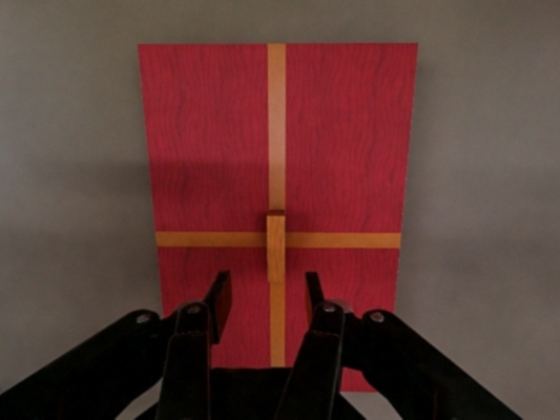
[INFO] estimated depth of the spot at column 27, row 347: 12.8 in
[INFO] est. distance the spot at column 1, row 370 to the spot at column 27, row 347: 2.0 in
[INFO] the spot at column 222, row 402 z distance from camera: 2.9 in
[INFO] the spot at column 1, row 370 camera range: 13.1 in
[INFO] d(the spot at column 273, row 368, the spot at column 222, row 402): 0.7 in
